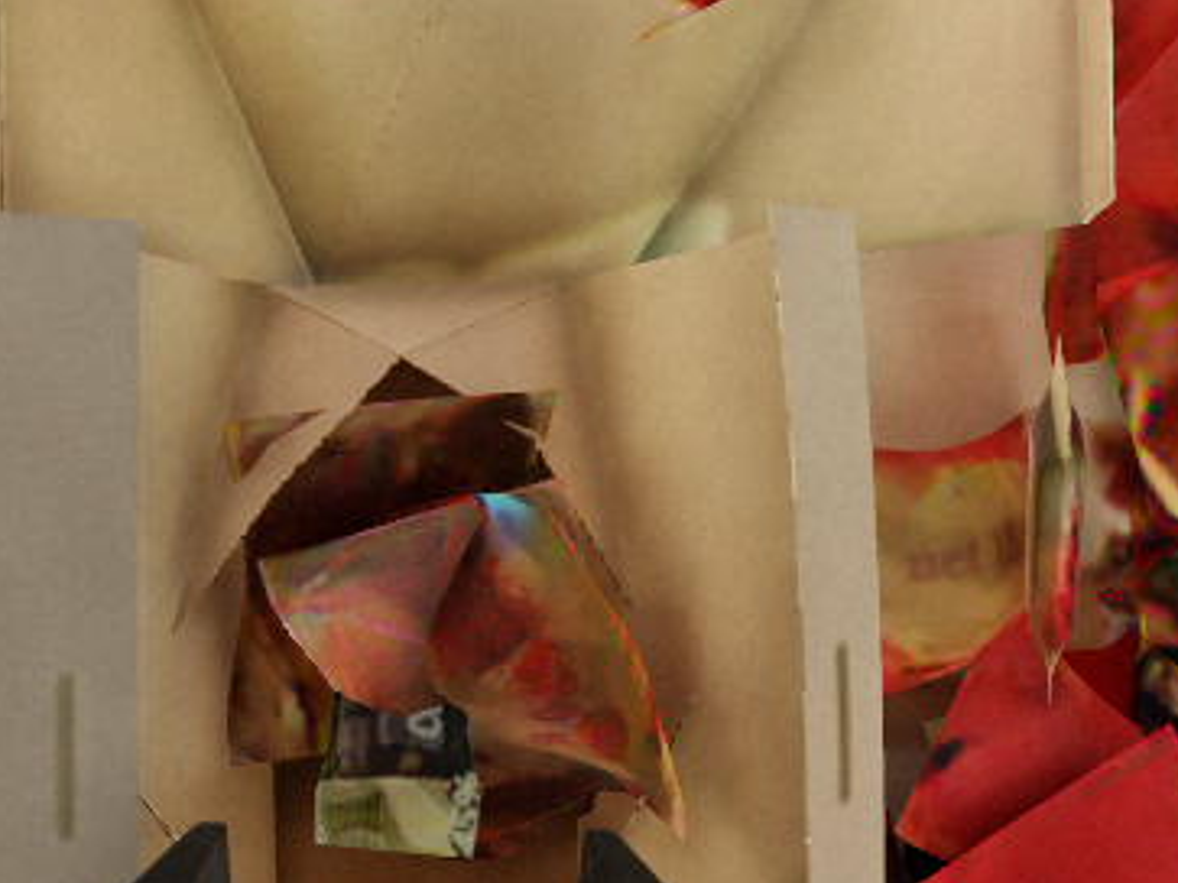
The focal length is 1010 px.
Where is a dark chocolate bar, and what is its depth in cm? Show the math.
Position in the image: (420, 777)
Edges: (322, 767), (477, 782)
Size in pixels = sqrt((477 - 322)**2 + (782 - 767)**2) = 156 px
Real size ~ 2.6 cm
Distance from the camera = focal length * real size / size in pixels = 1010 * 2.6 / 156 = 16.8 cm
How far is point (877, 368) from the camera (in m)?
0.220
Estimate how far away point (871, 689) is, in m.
0.130
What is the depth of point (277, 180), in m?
0.184
